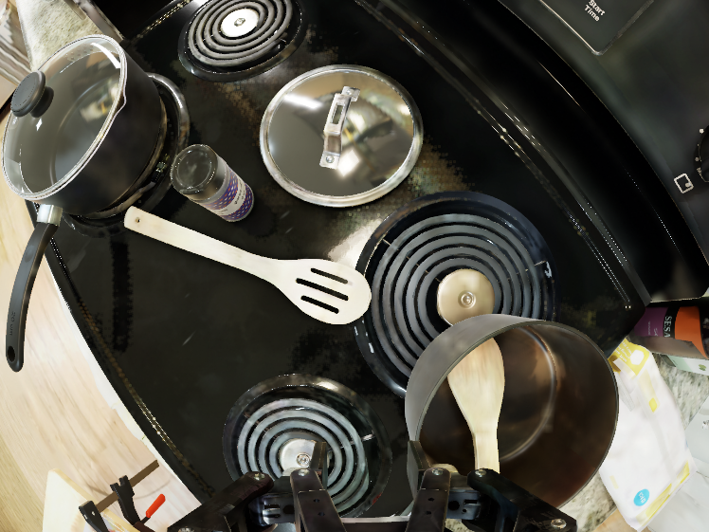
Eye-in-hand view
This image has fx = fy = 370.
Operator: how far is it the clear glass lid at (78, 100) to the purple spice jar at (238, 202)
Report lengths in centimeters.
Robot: ~21.0 centimetres
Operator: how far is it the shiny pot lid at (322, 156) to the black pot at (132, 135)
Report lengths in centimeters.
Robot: ~20.8 centimetres
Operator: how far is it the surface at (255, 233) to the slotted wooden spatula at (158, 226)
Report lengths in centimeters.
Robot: ~11.6 centimetres
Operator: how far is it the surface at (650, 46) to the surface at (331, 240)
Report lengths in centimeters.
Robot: ~33.9 centimetres
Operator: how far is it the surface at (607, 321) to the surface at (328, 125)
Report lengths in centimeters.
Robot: ~38.2 centimetres
